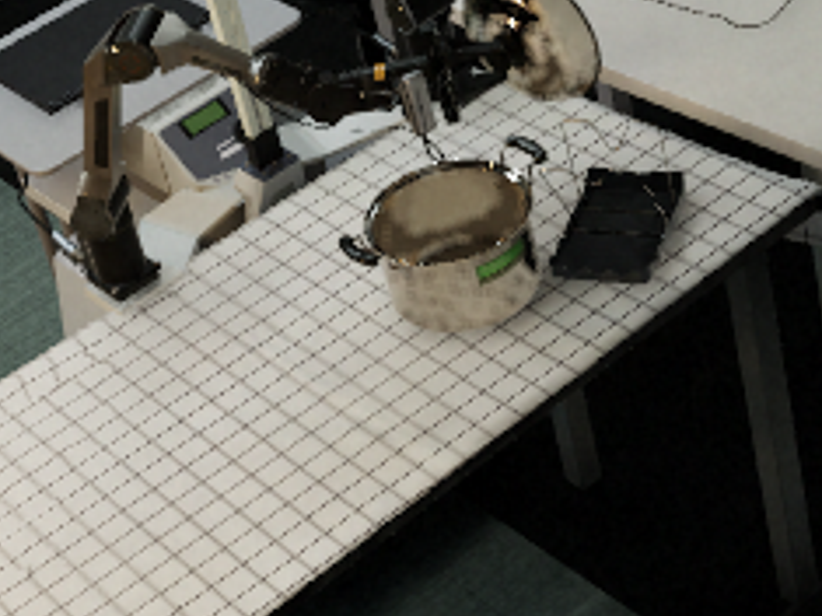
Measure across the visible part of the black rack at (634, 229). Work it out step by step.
True size ≈ 15.1 cm
Opposite edges: (567, 222), (674, 229)
Size in pixels = √((674 - 567)² + (229 - 222)²) = 107 px
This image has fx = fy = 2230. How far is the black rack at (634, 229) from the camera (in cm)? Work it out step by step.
Depth = focal length × true size / size in pixels = 2230 × 15.1 / 107 = 314.7 cm
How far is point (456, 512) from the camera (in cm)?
370.1
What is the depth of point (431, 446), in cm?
272.1
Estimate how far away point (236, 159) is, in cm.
338.7
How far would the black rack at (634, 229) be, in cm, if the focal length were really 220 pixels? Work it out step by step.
Depth = focal length × true size / size in pixels = 220 × 15.1 / 107 = 31.0 cm
